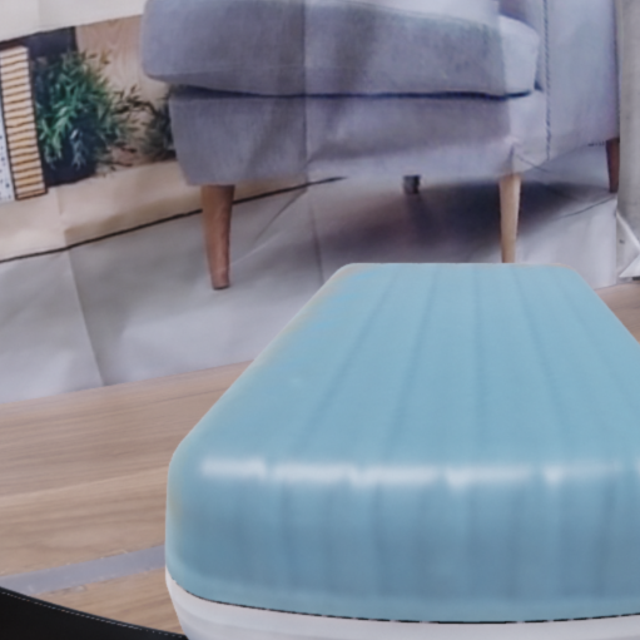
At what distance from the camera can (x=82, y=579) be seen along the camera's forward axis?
285 millimetres

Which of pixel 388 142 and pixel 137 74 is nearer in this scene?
pixel 137 74

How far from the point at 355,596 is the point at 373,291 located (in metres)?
0.080

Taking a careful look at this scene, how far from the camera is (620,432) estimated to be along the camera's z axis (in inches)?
2.42

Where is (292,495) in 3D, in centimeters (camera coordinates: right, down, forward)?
(-0.4, 2.0, 6.4)

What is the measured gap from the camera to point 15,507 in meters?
0.347

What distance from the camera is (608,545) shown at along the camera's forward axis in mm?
56

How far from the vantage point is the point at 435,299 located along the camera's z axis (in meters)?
0.122

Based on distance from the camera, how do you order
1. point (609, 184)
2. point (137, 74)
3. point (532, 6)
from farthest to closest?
1. point (609, 184)
2. point (532, 6)
3. point (137, 74)

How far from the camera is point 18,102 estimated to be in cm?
42.3

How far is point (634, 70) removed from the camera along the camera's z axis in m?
0.701

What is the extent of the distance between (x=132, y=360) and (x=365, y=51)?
0.376 m

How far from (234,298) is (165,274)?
0.239ft

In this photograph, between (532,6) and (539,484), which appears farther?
(532,6)

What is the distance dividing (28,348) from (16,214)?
4.82 inches

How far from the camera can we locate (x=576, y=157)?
669mm

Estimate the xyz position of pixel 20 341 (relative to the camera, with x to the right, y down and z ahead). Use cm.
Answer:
(-27.6, 2.3, 49.3)
